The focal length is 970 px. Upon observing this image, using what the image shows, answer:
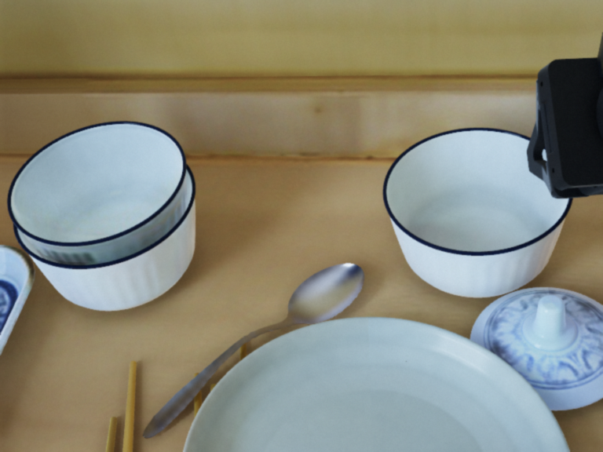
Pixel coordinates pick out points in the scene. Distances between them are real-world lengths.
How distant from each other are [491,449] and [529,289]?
11.2 cm

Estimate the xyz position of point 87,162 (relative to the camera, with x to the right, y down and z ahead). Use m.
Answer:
(-0.144, -0.043, 0.654)

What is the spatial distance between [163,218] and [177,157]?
0.185 ft

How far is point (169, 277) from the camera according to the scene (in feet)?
2.012

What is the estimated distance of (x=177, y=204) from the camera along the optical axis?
59.2cm

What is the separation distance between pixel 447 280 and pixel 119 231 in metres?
0.220

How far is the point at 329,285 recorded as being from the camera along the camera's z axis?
61.4 cm

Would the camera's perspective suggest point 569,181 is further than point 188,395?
No

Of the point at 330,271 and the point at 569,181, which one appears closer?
the point at 569,181

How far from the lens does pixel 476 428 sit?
522 mm

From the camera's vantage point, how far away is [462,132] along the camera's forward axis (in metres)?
0.628

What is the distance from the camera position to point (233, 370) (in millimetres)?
536

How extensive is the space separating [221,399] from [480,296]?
0.555 feet

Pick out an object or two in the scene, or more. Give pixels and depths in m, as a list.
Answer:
- white bowl [455,244]: 0.625 m
- steel spoon [329,293]: 0.612 m

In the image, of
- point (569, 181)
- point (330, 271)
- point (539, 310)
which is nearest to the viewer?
point (569, 181)

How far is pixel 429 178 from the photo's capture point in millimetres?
638

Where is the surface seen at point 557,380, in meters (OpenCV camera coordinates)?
(0.138, 0.084, 0.528)

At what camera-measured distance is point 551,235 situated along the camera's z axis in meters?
0.561
